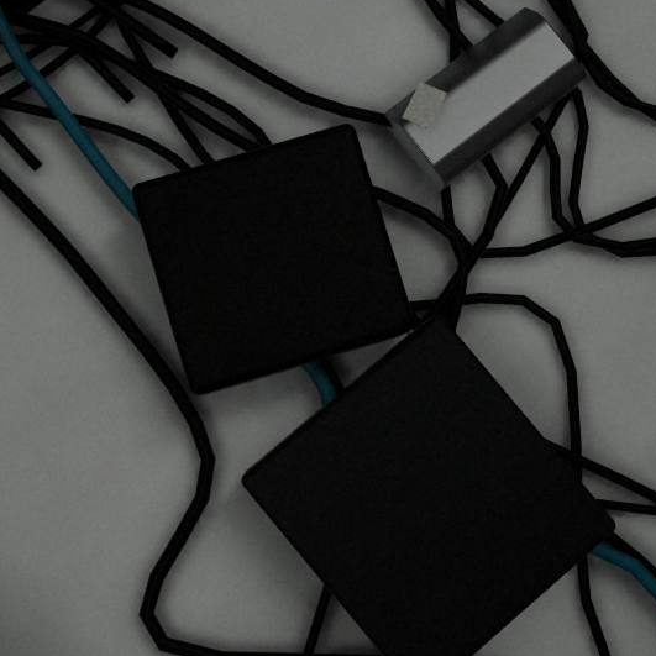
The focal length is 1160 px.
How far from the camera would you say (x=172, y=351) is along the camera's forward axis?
62.6 centimetres

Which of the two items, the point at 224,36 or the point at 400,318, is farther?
the point at 224,36

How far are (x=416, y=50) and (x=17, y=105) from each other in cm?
22.0

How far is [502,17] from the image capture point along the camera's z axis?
2.127ft

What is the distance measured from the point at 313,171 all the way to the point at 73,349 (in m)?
0.16

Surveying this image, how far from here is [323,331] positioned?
0.57m

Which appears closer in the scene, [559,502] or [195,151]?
[559,502]

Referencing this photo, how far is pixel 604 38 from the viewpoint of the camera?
65.0cm

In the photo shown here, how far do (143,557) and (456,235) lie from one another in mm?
239

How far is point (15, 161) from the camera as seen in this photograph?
2.067 ft

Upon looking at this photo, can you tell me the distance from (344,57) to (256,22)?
52 mm

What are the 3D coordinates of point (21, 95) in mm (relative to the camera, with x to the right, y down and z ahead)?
(-167, -127, 633)

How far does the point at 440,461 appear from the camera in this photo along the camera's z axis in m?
0.58

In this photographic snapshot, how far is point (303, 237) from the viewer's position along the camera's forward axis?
1.889ft

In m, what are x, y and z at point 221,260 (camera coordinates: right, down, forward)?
(-0.052, -0.034, 0.573)

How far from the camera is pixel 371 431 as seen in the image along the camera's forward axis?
0.58 metres
